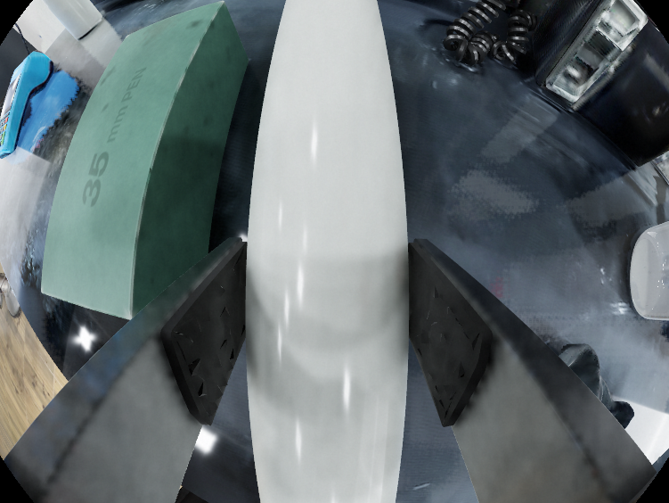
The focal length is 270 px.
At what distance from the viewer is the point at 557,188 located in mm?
121

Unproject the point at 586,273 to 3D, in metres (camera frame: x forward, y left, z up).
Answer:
(0.112, -0.152, -0.013)

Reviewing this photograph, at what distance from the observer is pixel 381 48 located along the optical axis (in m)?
0.07

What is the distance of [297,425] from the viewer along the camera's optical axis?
0.156ft

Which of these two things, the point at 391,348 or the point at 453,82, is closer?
the point at 391,348

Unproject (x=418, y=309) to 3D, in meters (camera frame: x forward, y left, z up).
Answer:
(0.063, -0.020, -0.014)

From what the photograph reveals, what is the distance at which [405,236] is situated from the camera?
65 mm

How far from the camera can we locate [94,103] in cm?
8.5

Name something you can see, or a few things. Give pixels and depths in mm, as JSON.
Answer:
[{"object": "green rectangular block", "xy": [110, 216], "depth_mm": 74}]

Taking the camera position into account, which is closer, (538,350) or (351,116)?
(538,350)

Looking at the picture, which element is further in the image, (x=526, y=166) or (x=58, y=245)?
(x=526, y=166)

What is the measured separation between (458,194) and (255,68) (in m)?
0.15

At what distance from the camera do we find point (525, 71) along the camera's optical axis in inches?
5.32

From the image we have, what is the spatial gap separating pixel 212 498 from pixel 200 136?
20.2 cm

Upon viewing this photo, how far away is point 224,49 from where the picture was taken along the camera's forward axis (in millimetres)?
108

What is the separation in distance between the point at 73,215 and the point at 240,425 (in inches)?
4.94

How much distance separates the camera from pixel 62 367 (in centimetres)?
11.9

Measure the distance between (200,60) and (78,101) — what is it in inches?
8.99
